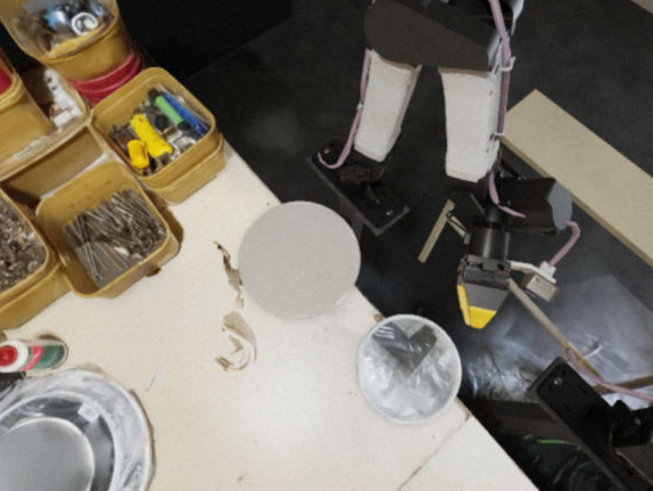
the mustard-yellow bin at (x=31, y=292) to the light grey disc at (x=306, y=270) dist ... 42.1 cm
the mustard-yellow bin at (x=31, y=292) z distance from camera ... 58.4 cm
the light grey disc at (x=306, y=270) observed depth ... 65.7 cm
